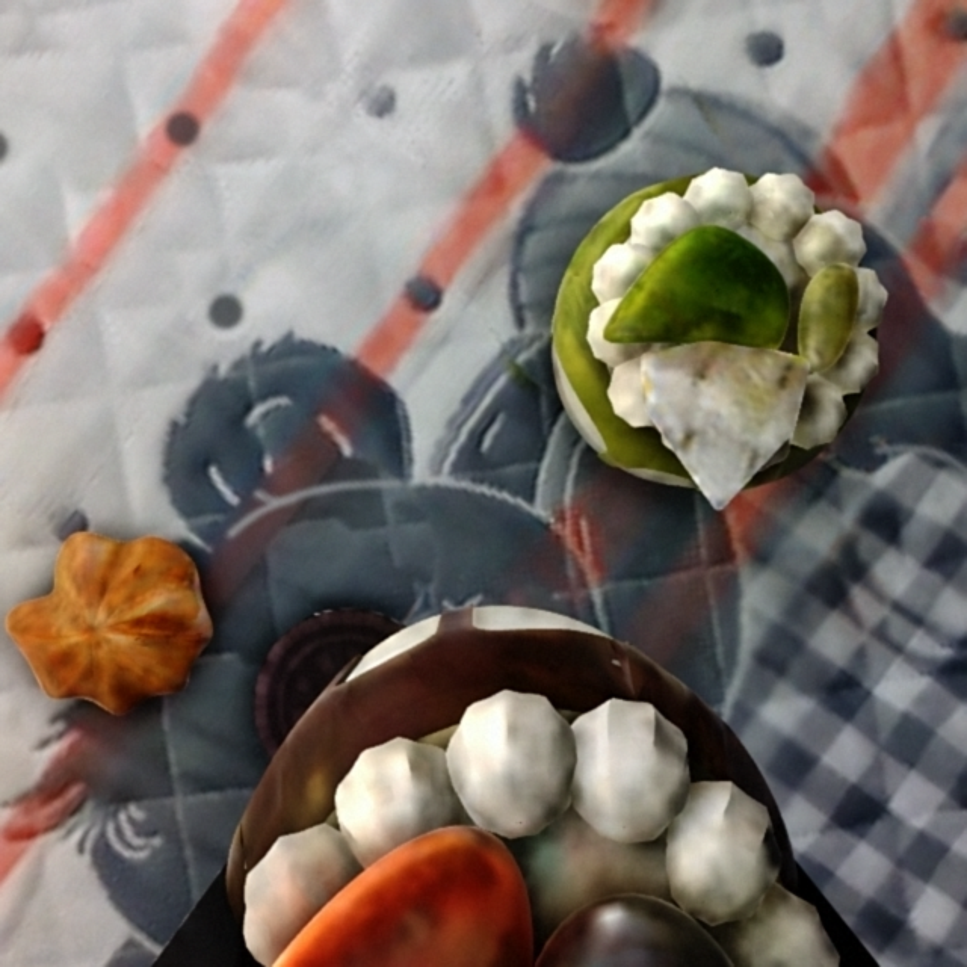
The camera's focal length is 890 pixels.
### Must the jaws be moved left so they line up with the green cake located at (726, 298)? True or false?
false

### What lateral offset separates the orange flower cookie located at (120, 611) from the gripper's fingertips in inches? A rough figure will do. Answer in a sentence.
Measured left/right from the fingertips, the orange flower cookie located at (120, 611) sits 3 inches to the left.

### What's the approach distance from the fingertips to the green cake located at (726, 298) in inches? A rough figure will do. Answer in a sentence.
Ignoring sideways offset, the green cake located at (726, 298) is ahead of the fingertips along the gripper's pointing direction by 3 inches.

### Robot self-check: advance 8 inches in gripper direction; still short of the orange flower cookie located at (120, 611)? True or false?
false

